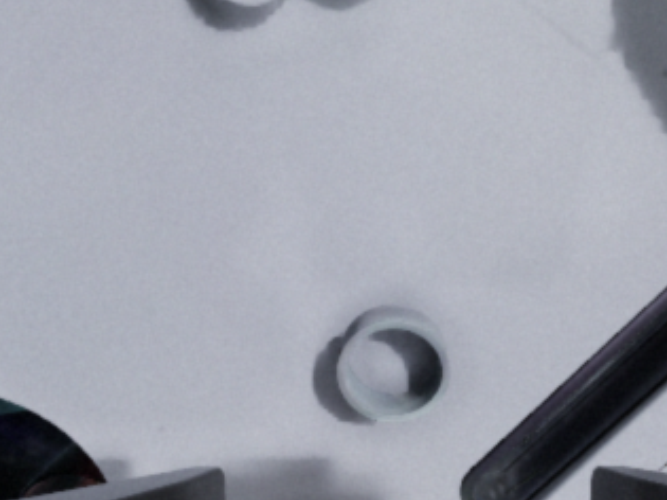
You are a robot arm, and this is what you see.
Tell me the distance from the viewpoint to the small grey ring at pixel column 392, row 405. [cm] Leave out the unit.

13

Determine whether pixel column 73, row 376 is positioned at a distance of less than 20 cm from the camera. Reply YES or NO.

YES

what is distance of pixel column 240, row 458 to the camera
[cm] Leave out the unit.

15

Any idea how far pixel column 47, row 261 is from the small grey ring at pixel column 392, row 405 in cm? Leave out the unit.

9

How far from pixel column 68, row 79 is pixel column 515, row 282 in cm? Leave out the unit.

11

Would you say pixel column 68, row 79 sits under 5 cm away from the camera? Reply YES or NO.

NO

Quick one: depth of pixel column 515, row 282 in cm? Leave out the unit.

13

